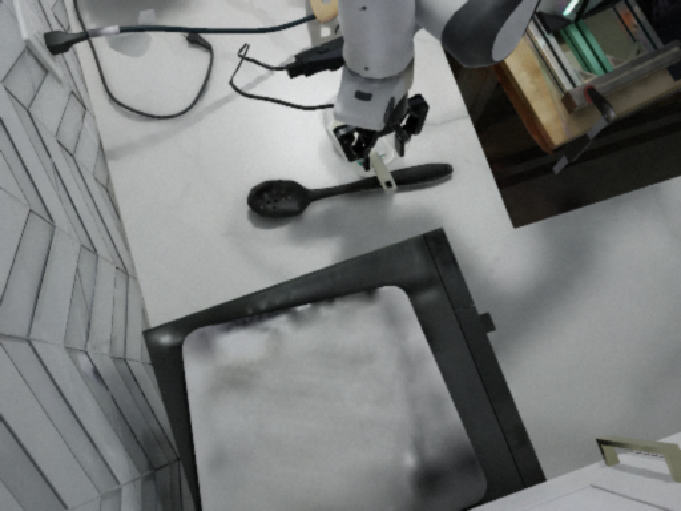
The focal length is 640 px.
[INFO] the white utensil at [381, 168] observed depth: 1.035 meters
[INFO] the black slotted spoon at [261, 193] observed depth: 1.085 meters
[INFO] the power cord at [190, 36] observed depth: 1.143 meters
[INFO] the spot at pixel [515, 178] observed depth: 2.096 meters
